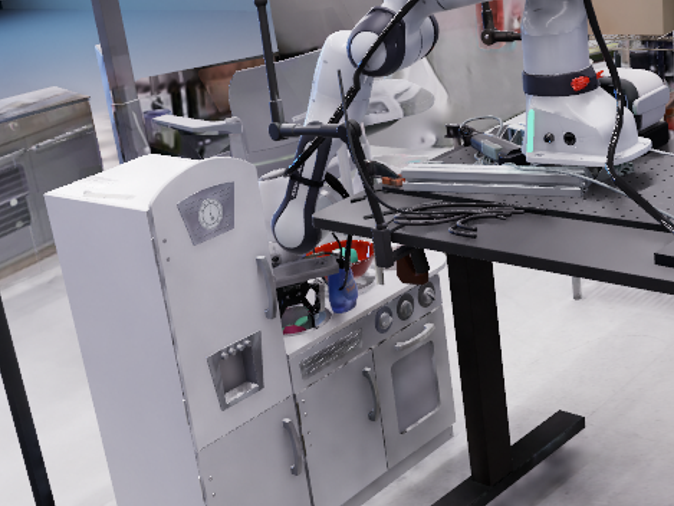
Which lies at the greater depth: the toy fridge door at <240, 373> or the toy oven door at <426, 393>? Answer: The toy oven door
Identify whichever of the toy cupboard door at <357, 431> and point <171, 338> lies farther from the camera. Answer: The toy cupboard door at <357, 431>
Which is at a greater distance from the camera, point <183, 210> or point <543, 351>? Answer: Point <543, 351>
Find the depth of point <259, 398>. Answer: ~7.5 ft
